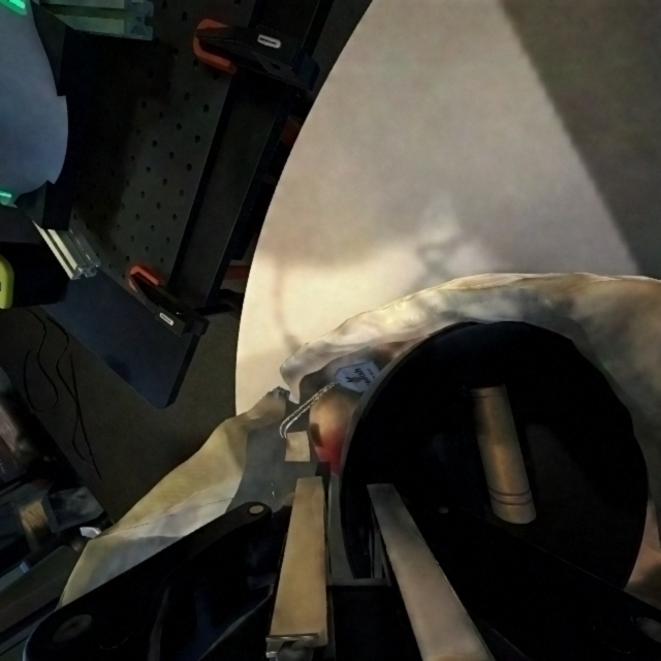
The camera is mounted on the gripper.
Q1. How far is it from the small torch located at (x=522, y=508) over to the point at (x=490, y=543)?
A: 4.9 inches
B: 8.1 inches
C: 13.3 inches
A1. A

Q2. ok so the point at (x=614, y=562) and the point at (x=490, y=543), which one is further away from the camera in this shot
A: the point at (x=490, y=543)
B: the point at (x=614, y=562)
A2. B

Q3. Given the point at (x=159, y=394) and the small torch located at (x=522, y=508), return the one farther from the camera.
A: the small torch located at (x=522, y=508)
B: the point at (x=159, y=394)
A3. B

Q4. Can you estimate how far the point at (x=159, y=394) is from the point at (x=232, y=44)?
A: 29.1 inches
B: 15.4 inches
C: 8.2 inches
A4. B

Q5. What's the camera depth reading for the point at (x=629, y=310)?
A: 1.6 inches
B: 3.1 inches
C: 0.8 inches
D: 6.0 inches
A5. B

